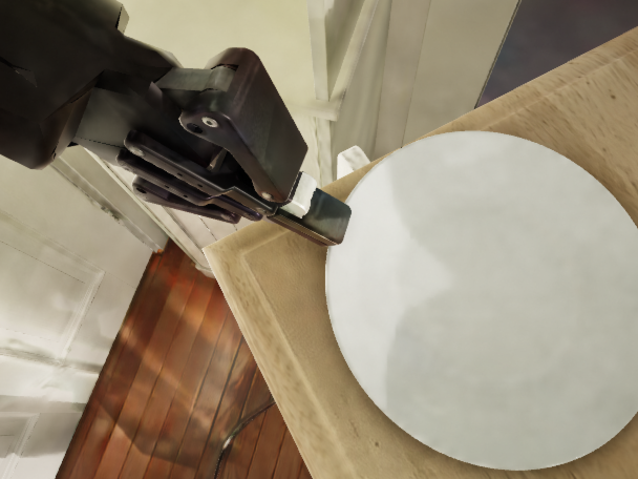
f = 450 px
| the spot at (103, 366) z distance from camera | 114.8 cm |
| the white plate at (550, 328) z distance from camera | 23.6 cm |
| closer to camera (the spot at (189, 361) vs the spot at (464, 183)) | The spot at (464, 183) |
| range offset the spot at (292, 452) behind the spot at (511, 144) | 79.4 cm |
